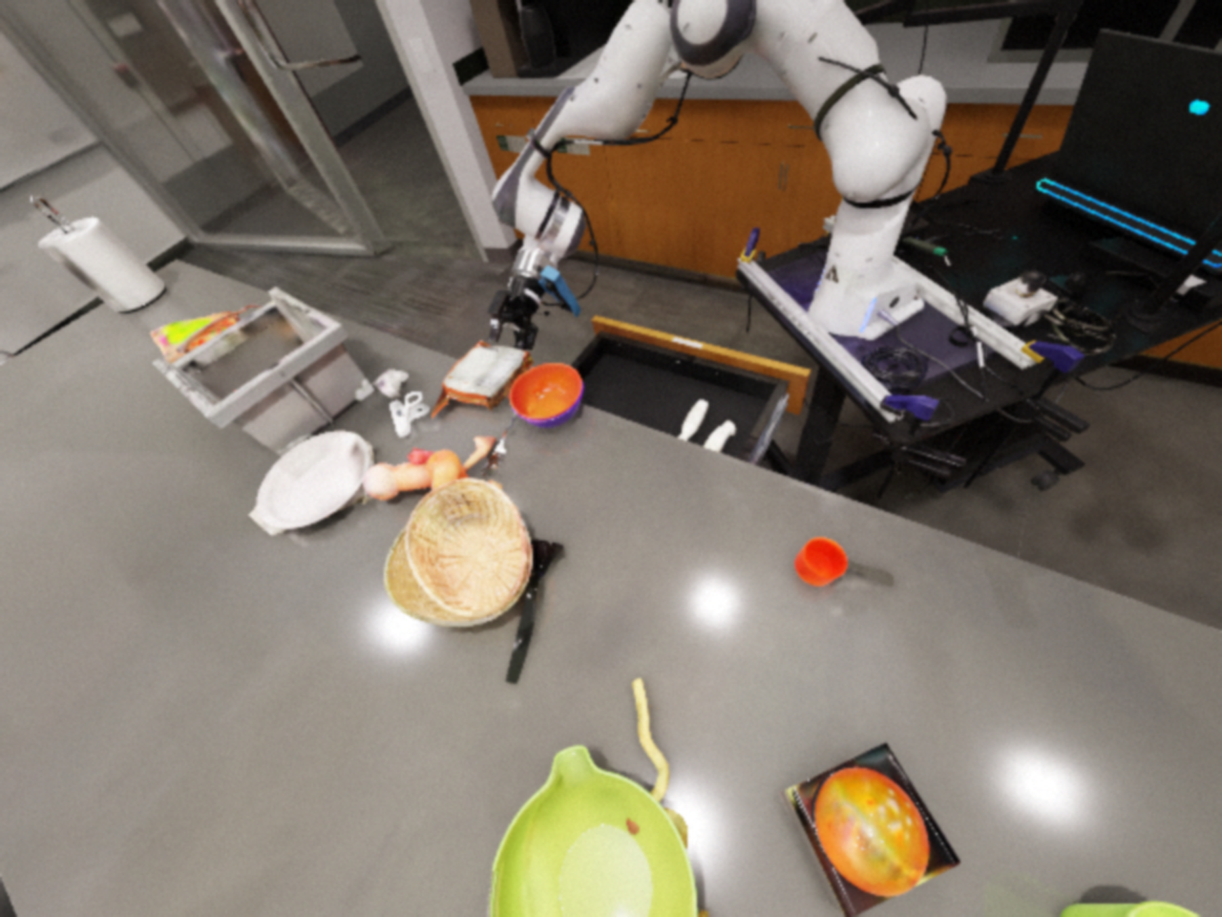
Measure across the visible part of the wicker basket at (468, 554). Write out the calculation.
True size ≈ 16.5 cm
Edge pixels: (414, 575), (520, 522)
Size in pixels = √((520 - 414)² + (575 - 522)²) = 119 px
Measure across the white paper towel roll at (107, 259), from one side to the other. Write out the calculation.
True size ≈ 15.9 cm
Edge pixels: (84, 284), (123, 242)
Size in pixels = √((123 - 84)² + (284 - 242)²) = 57 px
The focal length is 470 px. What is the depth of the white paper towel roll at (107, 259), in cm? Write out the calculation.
Depth = focal length · true size / size in pixels = 470 · 15.9 / 57 = 131.1 cm
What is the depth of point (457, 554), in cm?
74.0
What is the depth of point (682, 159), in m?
2.051
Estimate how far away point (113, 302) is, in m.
1.423
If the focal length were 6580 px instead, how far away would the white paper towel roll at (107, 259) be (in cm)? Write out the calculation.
Depth = focal length · true size / size in pixels = 6580 · 15.9 / 57 = 1835.5 cm
